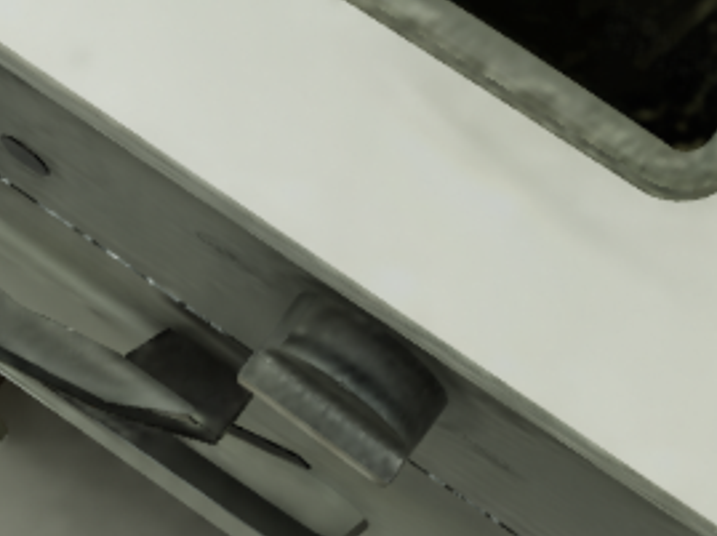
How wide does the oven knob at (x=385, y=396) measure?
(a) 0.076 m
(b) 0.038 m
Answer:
b
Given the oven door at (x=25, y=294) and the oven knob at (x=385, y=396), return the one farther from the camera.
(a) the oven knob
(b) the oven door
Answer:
b
